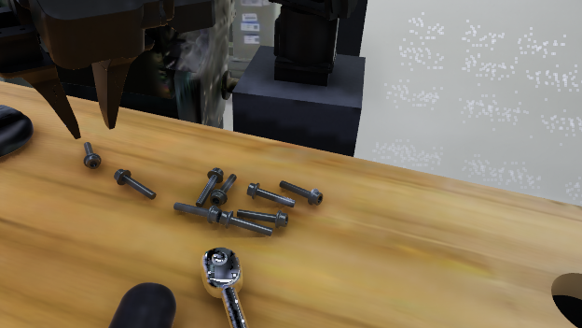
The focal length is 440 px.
Question: Which has the larger depth value, the dark steel bolt at 121,178 or the spot at 172,54?
A: the dark steel bolt at 121,178
B: the spot at 172,54
Answer: B

Question: Compute the depth of the spot at 309,31 in camera coordinates.
A: 18.5 in
B: 27.6 in
C: 61.5 in
D: 41.2 in
Answer: A

Question: Distance of the dark steel bolt at 121,178 relative to the spot at 129,16?
A: 5.8 in
B: 10.6 in
Answer: A

